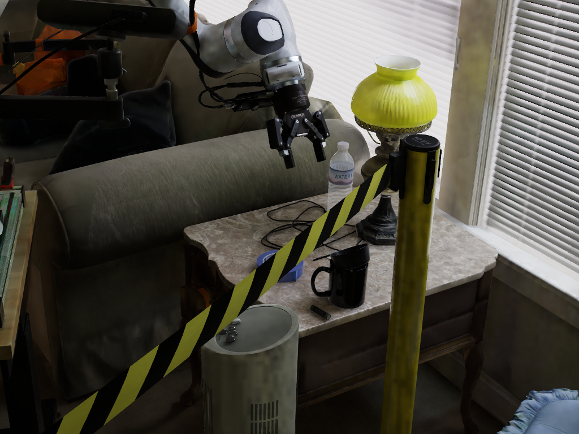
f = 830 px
What depth would a depth sensor at the camera report for the striped barrier @ <148, 374>?

roughly 0.9 metres

Tell me how far it is between the black mug @ <346, 291> and the yellow table lamp @ <394, 95>.

roughly 0.5 metres

the black mug @ <346, 291> or the yellow pole @ <411, 294> nearer to camera

the yellow pole

Depth to the point at <134, 200>, please.

roughly 2.0 metres

Now determine: the black cable @ <324, 209> or the yellow table lamp @ <394, 95>, which is farther from the camera?

the black cable

How far from the camera would you say the black measuring cup @ <350, 259> is?

roughly 1.7 metres

camera to the point at <85, 125> distance pls

roughly 2.4 metres

Could you work out the distance between the black cable @ <324, 209> and the yellow pole @ <411, 294>?

roughly 0.7 metres

